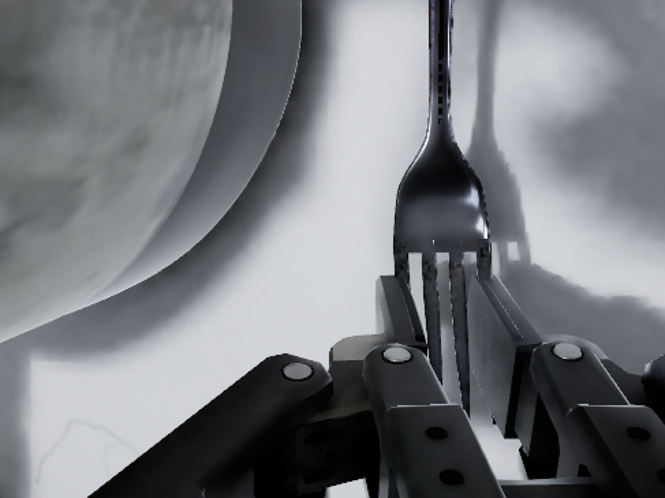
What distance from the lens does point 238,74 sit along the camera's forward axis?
7.17 inches

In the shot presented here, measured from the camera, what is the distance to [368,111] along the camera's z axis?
0.205 m

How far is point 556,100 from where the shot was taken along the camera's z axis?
17.9 centimetres

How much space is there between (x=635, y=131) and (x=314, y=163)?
0.303 ft

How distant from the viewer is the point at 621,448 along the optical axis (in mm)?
93

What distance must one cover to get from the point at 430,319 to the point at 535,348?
3.4 cm

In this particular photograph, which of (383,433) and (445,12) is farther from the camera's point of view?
(445,12)

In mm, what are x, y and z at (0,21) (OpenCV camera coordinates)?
(-54, -37, 110)

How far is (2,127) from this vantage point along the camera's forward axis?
4.72 inches

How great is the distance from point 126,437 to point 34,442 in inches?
2.48

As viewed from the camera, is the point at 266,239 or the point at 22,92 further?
the point at 266,239

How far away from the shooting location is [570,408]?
0.355 ft

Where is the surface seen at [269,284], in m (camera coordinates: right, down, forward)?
(-0.022, 0.012, 0.235)

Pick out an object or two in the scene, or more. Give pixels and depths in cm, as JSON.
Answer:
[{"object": "fork", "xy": [449, 198], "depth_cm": 16.4}]

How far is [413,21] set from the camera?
19.3 centimetres

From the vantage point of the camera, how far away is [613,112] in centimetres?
17.4

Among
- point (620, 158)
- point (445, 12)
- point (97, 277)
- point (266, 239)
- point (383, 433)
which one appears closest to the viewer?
point (383, 433)
